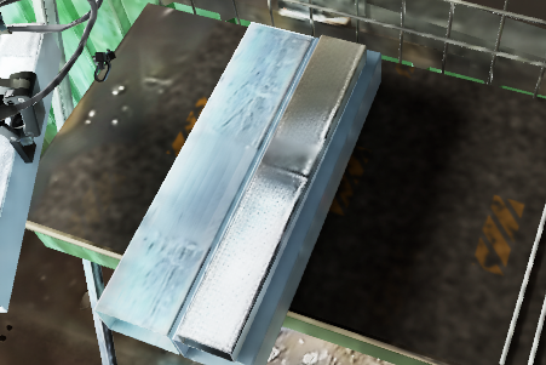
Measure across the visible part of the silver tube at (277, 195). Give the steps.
Actual size ≈ 5.4 cm
Opposite edges: (249, 183), (302, 207)
Size in pixels = sqrt((302 - 249)^2 + (207 - 183)^2) = 58 px
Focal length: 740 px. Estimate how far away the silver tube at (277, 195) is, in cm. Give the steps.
Distance from the camera = focal length * actual size / size in pixels = 740 * 5.4 / 58 = 68.9 cm
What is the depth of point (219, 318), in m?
0.620
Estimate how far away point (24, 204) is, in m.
0.684
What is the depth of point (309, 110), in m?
0.724
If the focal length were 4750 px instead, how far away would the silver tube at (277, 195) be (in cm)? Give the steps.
Distance from the camera = focal length * actual size / size in pixels = 4750 * 5.4 / 58 = 442.2 cm
